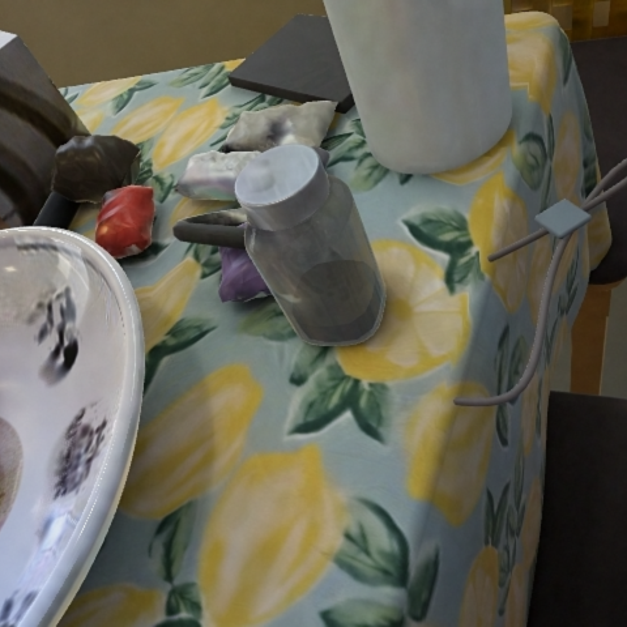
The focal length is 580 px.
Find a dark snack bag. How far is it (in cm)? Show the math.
Pixel: (109, 171)
Endpoints: (52, 169), (139, 169)
Size in pixels = 139 − 52 = 87 px
Real size ≈ 6.9 cm
Depth = focal length × real size / size in pixels = 580 × 6.9 / 87 = 46.0 cm
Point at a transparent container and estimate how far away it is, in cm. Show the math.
Pixel: (344, 284)
Endpoints: (273, 296), (370, 244)
Size in pixels = √((370 − 273)² + (296 − 244)²) = 110 px
Real size ≈ 5.5 cm
Depth = focal length × real size / size in pixels = 580 × 5.5 / 110 = 29.0 cm
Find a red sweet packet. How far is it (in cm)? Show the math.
Pixel: (132, 212)
Endpoints: (120, 258), (129, 185)
Size in pixels = √((129 − 120)² + (258 − 185)²) = 74 px
Real size ≈ 5.7 cm
Depth = focal length × real size / size in pixels = 580 × 5.7 / 74 = 44.7 cm
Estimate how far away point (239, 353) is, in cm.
33.9
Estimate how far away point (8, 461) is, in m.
0.341
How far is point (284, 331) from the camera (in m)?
0.337
